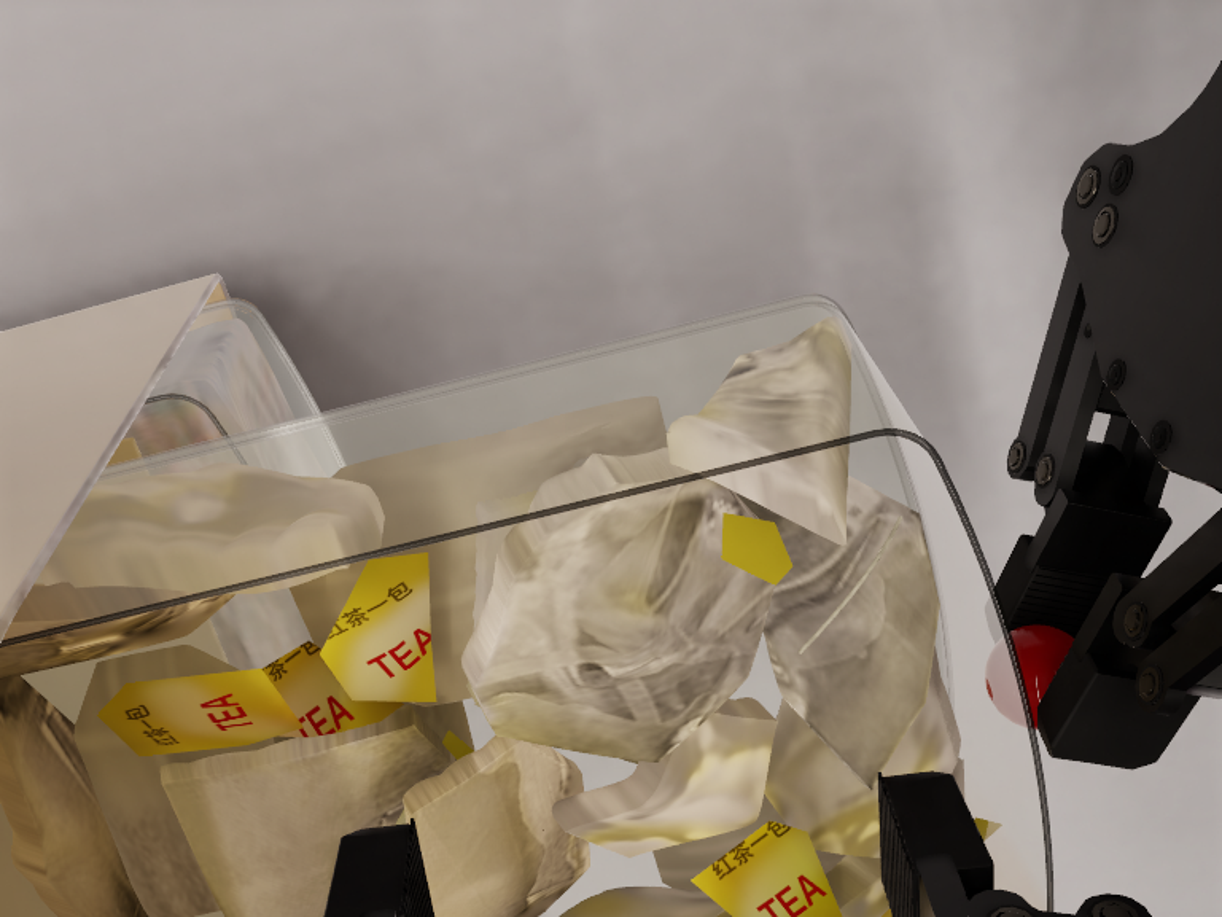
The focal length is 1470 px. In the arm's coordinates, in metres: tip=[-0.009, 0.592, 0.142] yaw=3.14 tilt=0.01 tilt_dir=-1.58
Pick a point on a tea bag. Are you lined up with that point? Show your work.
Tea bag: at (252, 701)
Where the gripper would land: (630, 651)
Offset right in the image ≈ -0.058 m
Offset up in the image ≈ -0.003 m
Image right, in the arm's axes = (cos(yaw), sin(yaw)) = (cos(3.14), sin(3.14)) = (-1.000, 0.002)
Image up, in the arm's axes = (-sin(yaw), cos(yaw)) = (-0.002, -1.000)
Move = offset right × image right + offset up × image up = -0.058 × (-1.000, 0.002) + (-0.003) × (-0.002, -1.000) = (0.058, 0.003) m
Target = tip + move = (-0.009, 0.592) + (0.058, 0.003) = (0.049, 0.595) m
Length of the move = √(0.058² + 0.003²) = 0.058 m
Lined up (within 0.02 m)? 0.058 ≥ 0.02, so no
